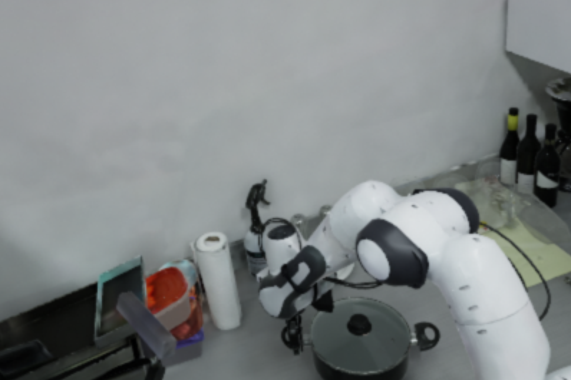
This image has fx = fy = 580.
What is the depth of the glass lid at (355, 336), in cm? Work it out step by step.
Real size ≈ 24.2 cm
Edges: (310, 336), (411, 336)
Size in the image = 411 − 310 = 101 px
Distance from the camera = focal length × real size ÷ size in the image = 580 × 24.2 ÷ 101 = 139.0 cm
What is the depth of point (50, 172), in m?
1.572
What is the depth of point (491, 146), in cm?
205.2
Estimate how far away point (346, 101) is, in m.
1.784
